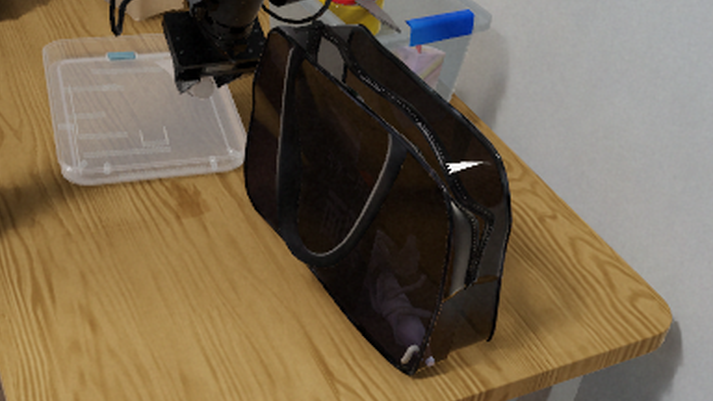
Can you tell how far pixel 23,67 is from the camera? Maybe 44.2 inches.
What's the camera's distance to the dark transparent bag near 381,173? It's about 29.9 inches away.
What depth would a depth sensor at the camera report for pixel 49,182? About 37.6 inches from the camera.
